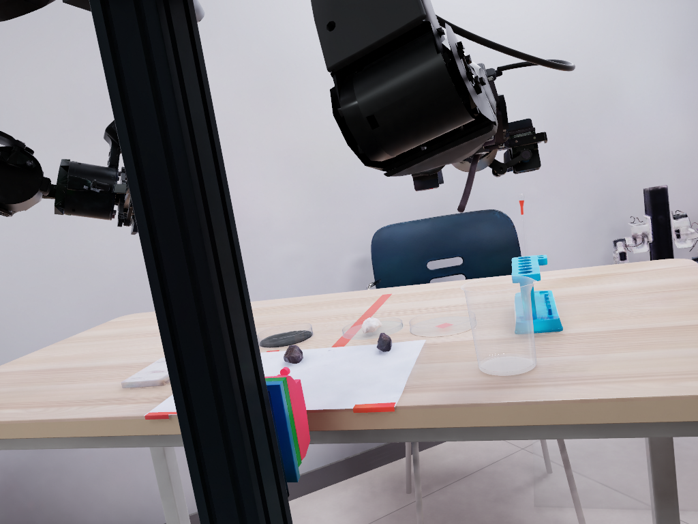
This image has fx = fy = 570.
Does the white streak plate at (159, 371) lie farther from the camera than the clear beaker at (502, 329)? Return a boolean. True
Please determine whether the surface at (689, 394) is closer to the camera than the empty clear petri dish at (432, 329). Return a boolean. True
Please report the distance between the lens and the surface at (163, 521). ~1686 millimeters.
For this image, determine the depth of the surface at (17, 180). ~562 millimeters.
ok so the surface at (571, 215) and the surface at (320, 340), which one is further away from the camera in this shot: The surface at (571, 215).
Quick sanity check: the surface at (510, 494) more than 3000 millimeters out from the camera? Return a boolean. False
